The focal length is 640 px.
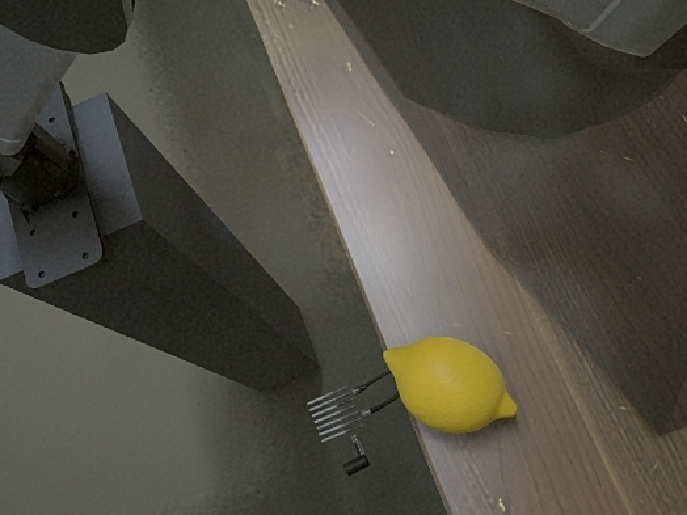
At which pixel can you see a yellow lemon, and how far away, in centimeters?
(430, 375), 41.1 centimeters

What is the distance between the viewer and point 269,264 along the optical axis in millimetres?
1452

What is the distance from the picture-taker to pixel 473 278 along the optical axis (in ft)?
1.594

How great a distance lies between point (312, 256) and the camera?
1443mm

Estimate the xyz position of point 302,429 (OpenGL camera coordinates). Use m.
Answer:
(-0.086, -0.355, -1.329)

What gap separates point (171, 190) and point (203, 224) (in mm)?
101

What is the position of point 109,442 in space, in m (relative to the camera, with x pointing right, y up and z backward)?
(-0.507, -0.401, -1.378)

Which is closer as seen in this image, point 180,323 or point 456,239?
point 456,239

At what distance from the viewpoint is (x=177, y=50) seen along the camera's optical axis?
1672 mm

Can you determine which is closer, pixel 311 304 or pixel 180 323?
pixel 180 323

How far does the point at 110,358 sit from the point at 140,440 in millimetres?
201

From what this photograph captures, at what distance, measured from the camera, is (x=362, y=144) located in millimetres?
533

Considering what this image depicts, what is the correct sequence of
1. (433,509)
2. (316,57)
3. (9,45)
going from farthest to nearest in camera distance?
(433,509) > (316,57) > (9,45)

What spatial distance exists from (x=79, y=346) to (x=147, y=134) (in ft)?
1.799

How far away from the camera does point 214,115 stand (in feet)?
5.229

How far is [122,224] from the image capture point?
545 millimetres

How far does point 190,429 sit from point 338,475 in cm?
33.1

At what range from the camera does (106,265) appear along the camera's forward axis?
1.951 ft
